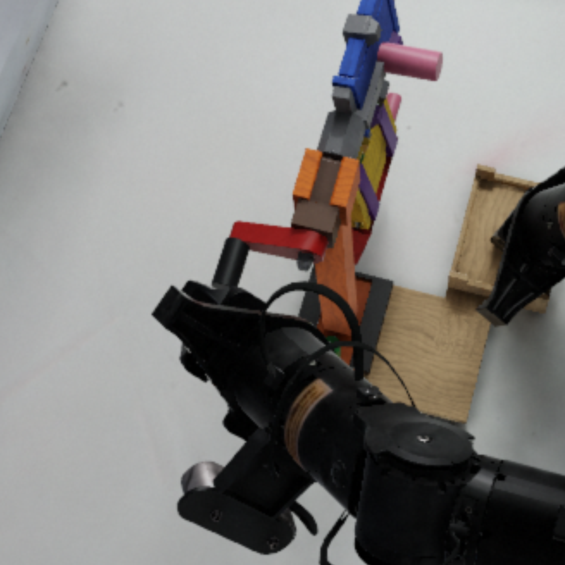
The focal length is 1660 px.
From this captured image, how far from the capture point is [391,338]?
1.287 m

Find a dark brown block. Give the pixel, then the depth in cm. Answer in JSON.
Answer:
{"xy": [314, 211], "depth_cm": 100.9}

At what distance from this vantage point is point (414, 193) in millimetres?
1333

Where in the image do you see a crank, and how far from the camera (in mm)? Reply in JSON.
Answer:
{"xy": [278, 238], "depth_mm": 1012}

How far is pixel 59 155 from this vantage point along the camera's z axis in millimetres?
1364

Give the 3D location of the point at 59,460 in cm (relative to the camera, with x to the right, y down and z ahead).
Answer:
(-16.9, 13.5, 128.4)

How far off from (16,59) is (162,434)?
32.9 cm

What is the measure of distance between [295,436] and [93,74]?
59.4 centimetres

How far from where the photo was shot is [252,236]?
101.8 cm

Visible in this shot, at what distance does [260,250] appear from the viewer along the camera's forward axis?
3.364ft

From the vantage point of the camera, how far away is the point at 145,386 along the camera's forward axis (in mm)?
1298

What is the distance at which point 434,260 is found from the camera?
4.312ft

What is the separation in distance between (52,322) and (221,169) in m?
0.182

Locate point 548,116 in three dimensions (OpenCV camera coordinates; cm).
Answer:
(21.7, -13.5, 134.7)

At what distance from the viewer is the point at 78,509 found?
1.272m

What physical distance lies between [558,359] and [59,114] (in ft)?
1.488
